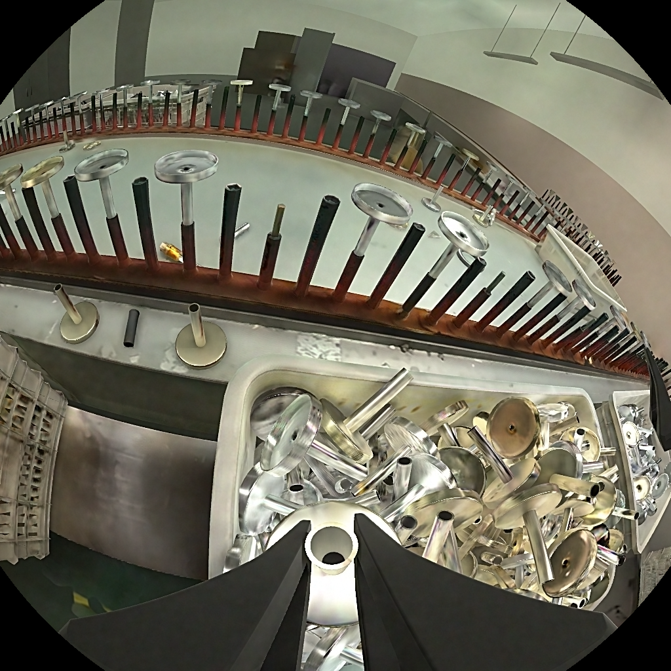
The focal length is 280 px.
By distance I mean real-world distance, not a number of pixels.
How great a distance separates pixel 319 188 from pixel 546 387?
0.615m

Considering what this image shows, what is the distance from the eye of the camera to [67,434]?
0.311 m

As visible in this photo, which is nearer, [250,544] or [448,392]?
[250,544]

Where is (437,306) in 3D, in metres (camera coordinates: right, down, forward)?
(0.147, -0.041, 0.386)

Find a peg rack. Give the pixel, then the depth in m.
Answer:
(259, 293), 0.348 m

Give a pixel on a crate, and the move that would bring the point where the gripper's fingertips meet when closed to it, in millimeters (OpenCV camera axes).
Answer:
(21, 371), offset (-447, -11, 141)

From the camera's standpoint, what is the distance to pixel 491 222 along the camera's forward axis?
0.866m

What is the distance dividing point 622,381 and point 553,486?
1.064m

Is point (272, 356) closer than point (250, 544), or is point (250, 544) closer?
point (250, 544)

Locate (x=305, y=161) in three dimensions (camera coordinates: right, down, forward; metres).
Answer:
(-0.085, -0.494, 0.689)

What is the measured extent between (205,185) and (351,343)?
0.467m

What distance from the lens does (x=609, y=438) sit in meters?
0.335

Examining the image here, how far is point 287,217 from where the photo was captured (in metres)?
0.505

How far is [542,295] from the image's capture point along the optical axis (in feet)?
1.173

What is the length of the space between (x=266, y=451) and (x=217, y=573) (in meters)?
0.102

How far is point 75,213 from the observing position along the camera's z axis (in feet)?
0.711

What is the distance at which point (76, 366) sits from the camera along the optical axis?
283 mm

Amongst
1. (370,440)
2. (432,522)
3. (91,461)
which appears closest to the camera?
(432,522)

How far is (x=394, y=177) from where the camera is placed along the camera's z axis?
802 mm
